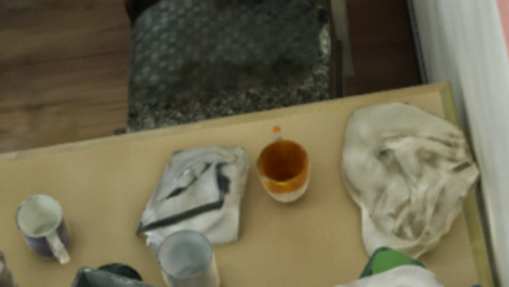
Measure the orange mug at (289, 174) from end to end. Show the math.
True span ≈ 9.7 cm
Edge pixels: (264, 148), (305, 190)
Apparent span = √((305 − 264)² + (190 − 148)²) = 59 px
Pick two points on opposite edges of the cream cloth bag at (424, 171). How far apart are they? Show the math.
True span ≈ 22.2 cm
Edge pixels: (350, 195), (472, 156)
Apparent span = √((472 − 350)² + (195 − 156)²) = 128 px
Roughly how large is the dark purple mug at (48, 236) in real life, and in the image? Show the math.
True span ≈ 12.1 cm
Edge pixels: (30, 197), (62, 263)
Apparent span = √((62 − 30)² + (263 − 197)²) = 73 px
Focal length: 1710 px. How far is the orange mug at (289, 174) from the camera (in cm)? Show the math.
Depth = focal length × true span ÷ apparent span = 1710 × 9.7 ÷ 59 = 281.1 cm
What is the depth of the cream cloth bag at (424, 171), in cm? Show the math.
Depth = focal length × true span ÷ apparent span = 1710 × 22.2 ÷ 128 = 296.6 cm
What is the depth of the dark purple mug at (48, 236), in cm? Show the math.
Depth = focal length × true span ÷ apparent span = 1710 × 12.1 ÷ 73 = 283.4 cm
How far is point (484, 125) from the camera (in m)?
2.713
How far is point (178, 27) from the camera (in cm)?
341.7
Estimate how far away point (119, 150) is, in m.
2.951
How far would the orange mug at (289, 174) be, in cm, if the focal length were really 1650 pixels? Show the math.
Depth = focal length × true span ÷ apparent span = 1650 × 9.7 ÷ 59 = 271.3 cm
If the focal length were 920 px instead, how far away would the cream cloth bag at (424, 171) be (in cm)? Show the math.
Depth = focal length × true span ÷ apparent span = 920 × 22.2 ÷ 128 = 159.6 cm
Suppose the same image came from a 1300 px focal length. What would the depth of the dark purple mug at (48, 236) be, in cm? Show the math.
Depth = focal length × true span ÷ apparent span = 1300 × 12.1 ÷ 73 = 215.5 cm
